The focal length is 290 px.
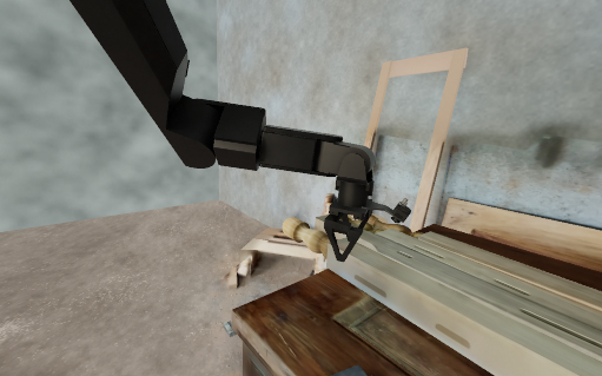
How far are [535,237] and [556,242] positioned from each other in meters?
0.071

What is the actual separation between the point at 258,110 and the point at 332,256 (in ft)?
1.276

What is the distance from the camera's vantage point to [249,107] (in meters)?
0.538

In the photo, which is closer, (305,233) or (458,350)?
(458,350)

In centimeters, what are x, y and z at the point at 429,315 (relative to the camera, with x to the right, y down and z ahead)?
(22.8, 22.5, 52.0)

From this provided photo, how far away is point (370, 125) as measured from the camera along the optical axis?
1.816m

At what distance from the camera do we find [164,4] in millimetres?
347

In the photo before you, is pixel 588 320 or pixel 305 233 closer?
pixel 588 320

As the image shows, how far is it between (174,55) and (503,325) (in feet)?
2.066

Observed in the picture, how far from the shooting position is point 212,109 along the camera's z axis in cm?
53.4

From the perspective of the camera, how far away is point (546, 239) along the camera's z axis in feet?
4.166

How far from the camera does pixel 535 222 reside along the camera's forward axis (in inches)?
51.47

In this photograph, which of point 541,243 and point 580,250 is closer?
point 580,250

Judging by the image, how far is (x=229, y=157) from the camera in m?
0.524

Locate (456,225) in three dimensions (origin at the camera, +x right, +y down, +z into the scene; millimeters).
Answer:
(823, 196, 1534)

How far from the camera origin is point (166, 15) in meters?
0.354

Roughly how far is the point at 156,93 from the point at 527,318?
674 mm

